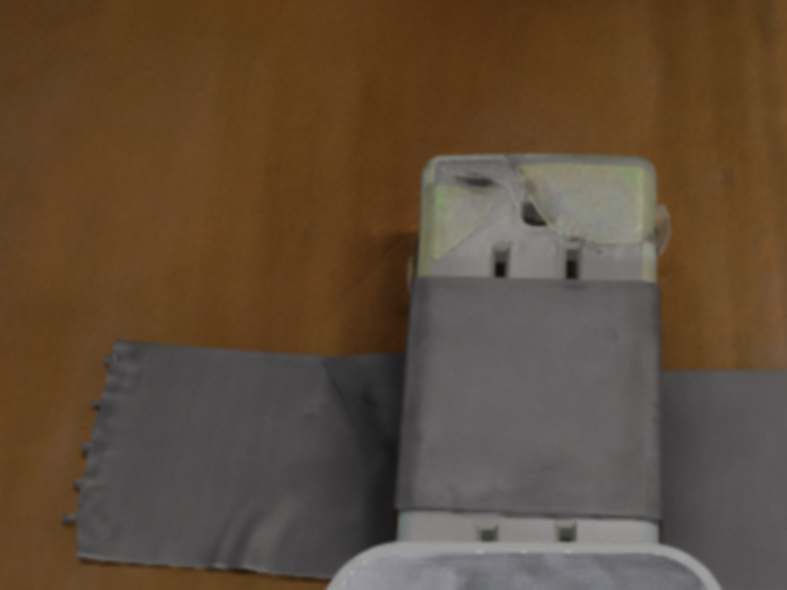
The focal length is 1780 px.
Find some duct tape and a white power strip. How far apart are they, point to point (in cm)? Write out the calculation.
Duct tape: at (562, 382), depth ≈ 30.0 cm
White power strip: at (534, 238), depth ≈ 31.7 cm
Offset across the image ≈ 2.7 cm
Depth offset = 31.7 − 30.0 = 1.7 cm
Total distance = √(offset across the image² + depth offset²) = √(2.7² + 1.7²) = 3.2 cm
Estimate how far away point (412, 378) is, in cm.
30.1
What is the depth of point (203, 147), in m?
0.365
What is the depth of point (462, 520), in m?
0.289
